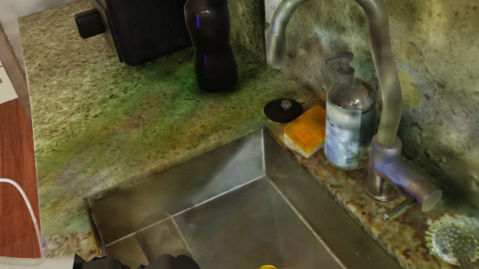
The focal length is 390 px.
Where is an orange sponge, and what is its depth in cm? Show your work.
Pixel: (306, 141)
Edge pixels: (299, 115), (321, 146)
Apparent span = sqrt((321 - 299)^2 + (146 - 115)^2) = 38 px
Actual span: about 7.7 cm
Depth = focal length * actual span / apparent span = 390 * 7.7 / 38 = 79.0 cm
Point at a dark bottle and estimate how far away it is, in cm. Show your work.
Pixel: (205, 5)
Edge pixels: (192, 42), (230, 37)
Apparent span = sqrt((230 - 192)^2 + (42 - 37)^2) = 38 px
Actual span: about 8.9 cm
Depth = focal length * actual span / apparent span = 390 * 8.9 / 38 = 91.3 cm
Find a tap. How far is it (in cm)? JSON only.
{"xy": [383, 161], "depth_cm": 58.3}
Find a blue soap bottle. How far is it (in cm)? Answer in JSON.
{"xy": [354, 151], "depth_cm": 65.7}
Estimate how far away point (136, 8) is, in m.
1.01
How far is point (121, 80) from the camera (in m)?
1.08
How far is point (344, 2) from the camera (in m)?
0.69
